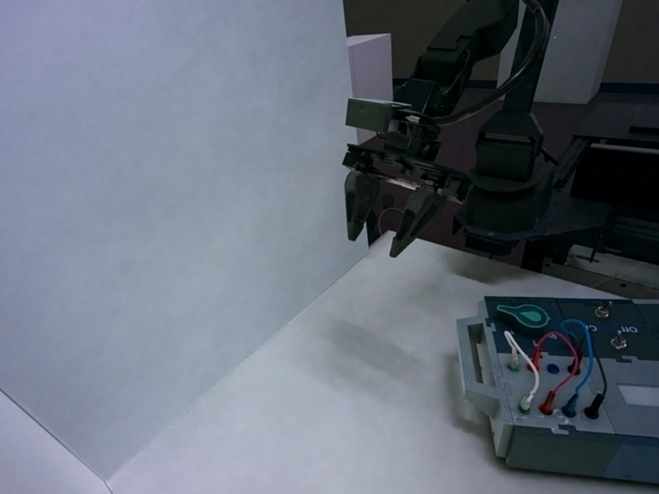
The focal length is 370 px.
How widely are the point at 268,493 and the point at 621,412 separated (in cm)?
42.6

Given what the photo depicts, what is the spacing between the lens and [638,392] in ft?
1.40

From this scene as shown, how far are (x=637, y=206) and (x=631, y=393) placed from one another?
0.42 meters

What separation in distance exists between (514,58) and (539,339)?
44.4 centimetres

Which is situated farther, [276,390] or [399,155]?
[276,390]

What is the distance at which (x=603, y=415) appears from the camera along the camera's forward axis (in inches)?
16.08

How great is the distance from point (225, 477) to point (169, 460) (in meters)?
0.09

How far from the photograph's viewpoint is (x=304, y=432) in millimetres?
527

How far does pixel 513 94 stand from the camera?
24.08 inches

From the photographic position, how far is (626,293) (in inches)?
30.61

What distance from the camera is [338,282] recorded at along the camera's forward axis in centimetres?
78.8

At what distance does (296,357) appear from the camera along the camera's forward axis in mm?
639

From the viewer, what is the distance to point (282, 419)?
1.800ft

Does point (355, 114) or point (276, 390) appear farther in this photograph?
point (276, 390)

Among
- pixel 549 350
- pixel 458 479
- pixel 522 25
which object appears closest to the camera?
pixel 458 479

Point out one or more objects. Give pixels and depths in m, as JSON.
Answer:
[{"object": "blue wire", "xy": [587, 375], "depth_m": 0.379}]

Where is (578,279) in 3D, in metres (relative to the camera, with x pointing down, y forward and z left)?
(0.072, 0.828, -0.559)

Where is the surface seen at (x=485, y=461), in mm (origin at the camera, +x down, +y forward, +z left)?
(271, 465, -196)
